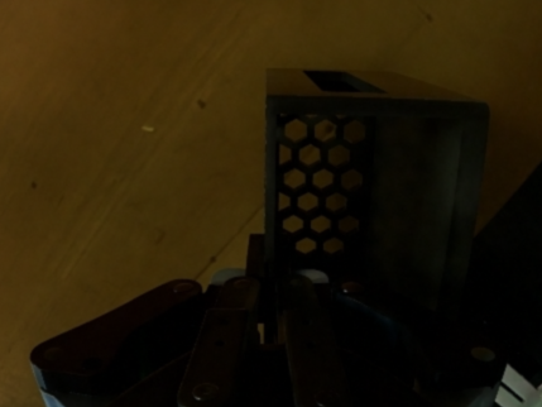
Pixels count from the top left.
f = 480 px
how much deeper in the frame is the spot at column 14, row 320 than the black basket located at column 404, row 164
Answer in cm.
14.7 centimeters

how much deeper in the frame is the white bracket located at column 541, row 403 than the spot at column 439, row 319
Answer in cm.
34.5 centimeters

So how far away from us is the spot at column 10, row 13 in this picture, in cm?
28.5 centimeters

